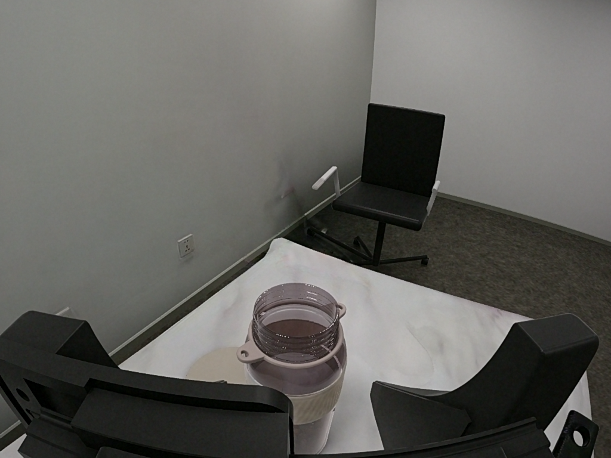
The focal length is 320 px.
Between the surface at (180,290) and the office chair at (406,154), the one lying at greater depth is the office chair at (406,154).
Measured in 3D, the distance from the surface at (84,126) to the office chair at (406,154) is 1.53 meters.
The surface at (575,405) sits 0.29 meters from the camera.
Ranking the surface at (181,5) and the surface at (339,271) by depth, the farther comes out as the surface at (181,5).
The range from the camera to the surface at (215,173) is 1.46 meters.
